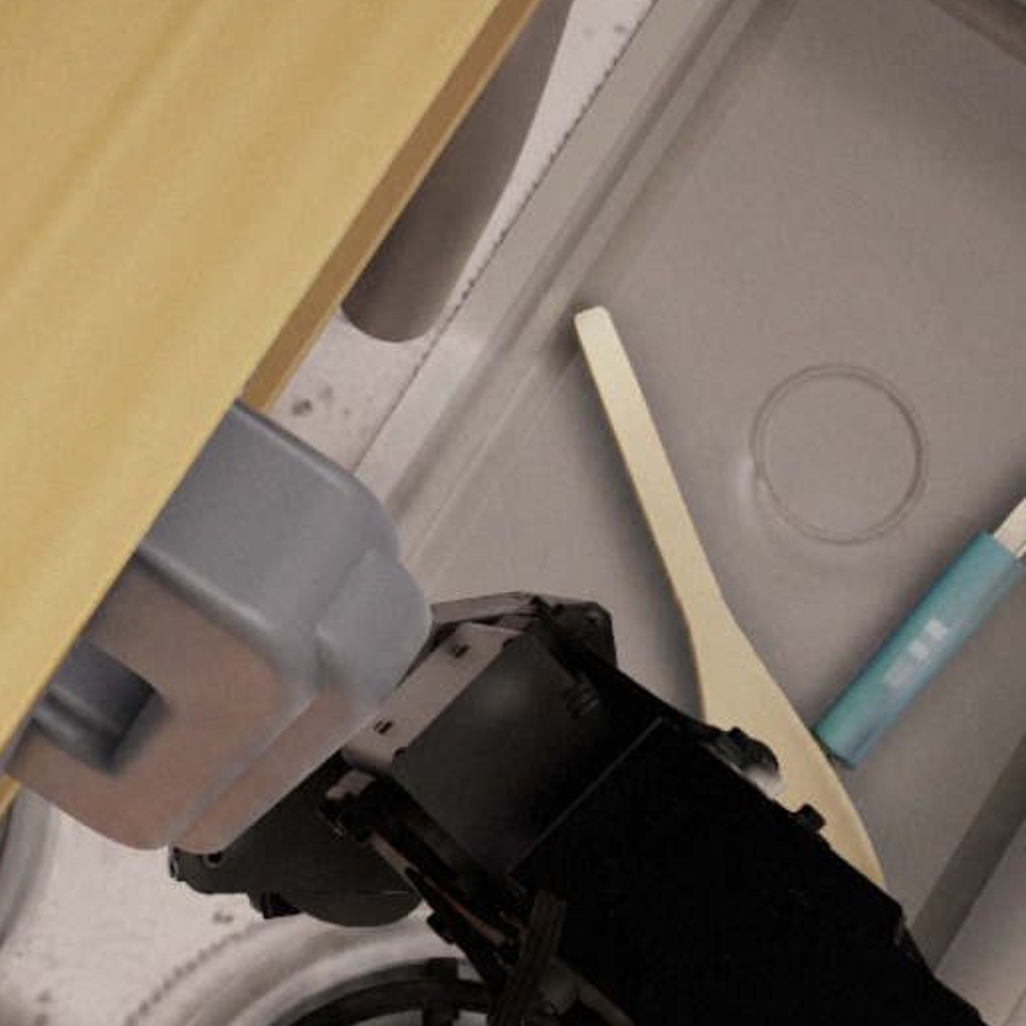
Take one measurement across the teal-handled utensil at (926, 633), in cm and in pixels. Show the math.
Physical span ≈ 1.4 cm
Opposite edges: (905, 615), (952, 656)
Span in the image = √((952 − 905)² + (656 − 615)²) = 62 px
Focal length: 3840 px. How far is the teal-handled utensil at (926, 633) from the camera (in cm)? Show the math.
Depth = focal length × physical span ÷ span in the image = 3840 × 1.4 ÷ 62 = 86.7 cm
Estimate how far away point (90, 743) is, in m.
0.437
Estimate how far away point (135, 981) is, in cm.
74.5
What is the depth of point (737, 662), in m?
0.830
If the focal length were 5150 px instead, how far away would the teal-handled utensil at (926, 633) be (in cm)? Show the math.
Depth = focal length × physical span ÷ span in the image = 5150 × 1.4 ÷ 62 = 116.3 cm
